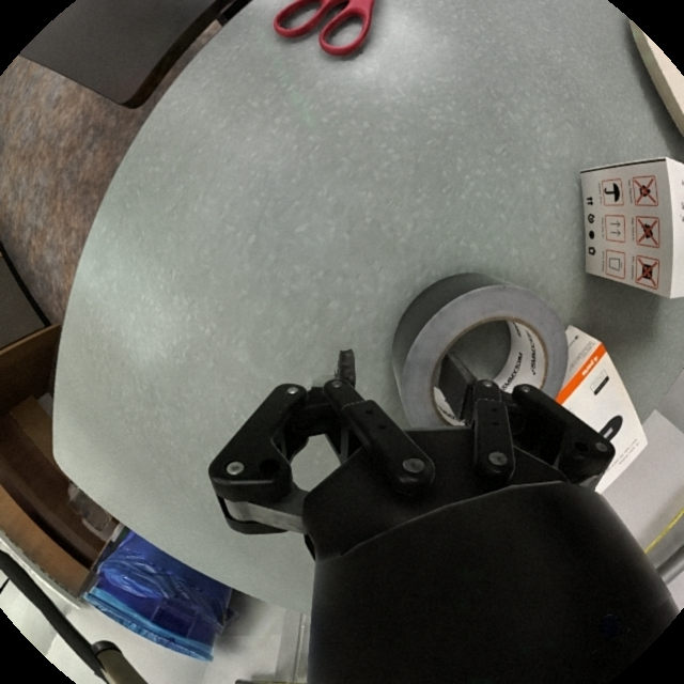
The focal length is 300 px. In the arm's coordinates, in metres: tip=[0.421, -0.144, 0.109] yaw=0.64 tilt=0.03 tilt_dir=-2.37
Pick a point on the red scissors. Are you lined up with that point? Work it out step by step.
Red scissors: at (362, 6)
Where the gripper would land: (390, 341)
Offset right in the image ≈ -0.024 m
Offset up in the image ≈ 0.256 m
Image right, in the arm's axes = (cos(yaw), sin(yaw)) = (cos(0.64), sin(0.64)) = (0.802, 0.597)
Image up, in the arm's axes = (-sin(yaw), cos(yaw)) = (-0.597, 0.802)
Move = offset right · image right + offset up · image up = -0.024 · (0.802, 0.597) + 0.256 · (-0.597, 0.802) = (-0.172, 0.191) m
New position = tip + move = (0.421, -0.144) + (-0.172, 0.191) = (0.249, 0.047) m
Distance to move = √((-0.172)² + 0.191²) = 0.257 m
Lined up (within 0.02 m)? 0.257 ≥ 0.02, so no
